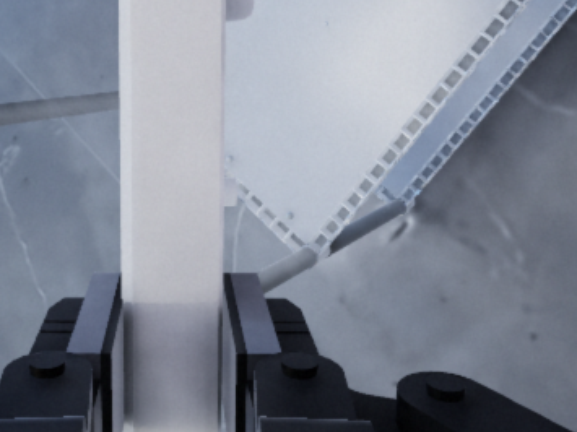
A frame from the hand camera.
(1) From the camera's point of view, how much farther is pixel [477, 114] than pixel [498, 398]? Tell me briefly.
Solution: By about 1015 mm.
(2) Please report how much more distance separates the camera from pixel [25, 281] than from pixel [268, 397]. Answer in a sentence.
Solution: It's 1499 mm deeper.
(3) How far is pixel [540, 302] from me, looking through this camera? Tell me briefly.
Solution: 1177 mm or so.
